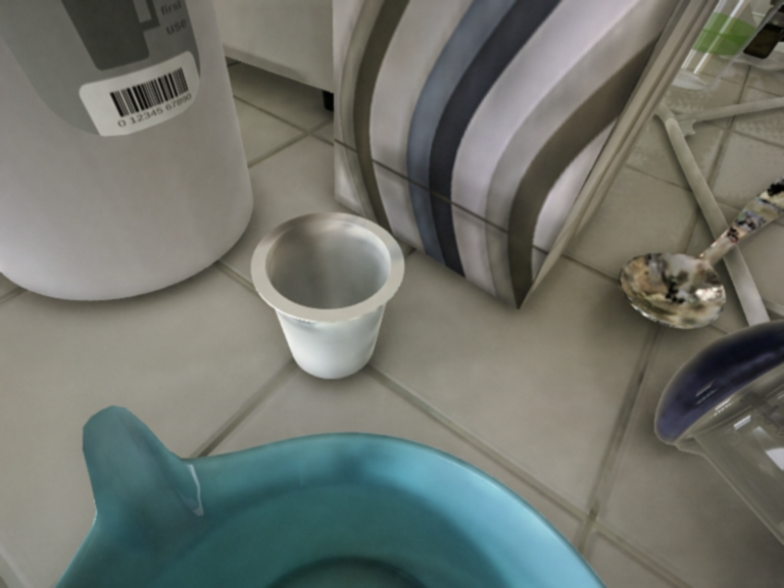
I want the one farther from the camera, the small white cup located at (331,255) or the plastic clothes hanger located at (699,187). the plastic clothes hanger
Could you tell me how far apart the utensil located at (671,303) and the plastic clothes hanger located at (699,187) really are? about 4.2 inches
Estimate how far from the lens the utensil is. about 7.5 inches
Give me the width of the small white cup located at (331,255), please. about 1.7 inches
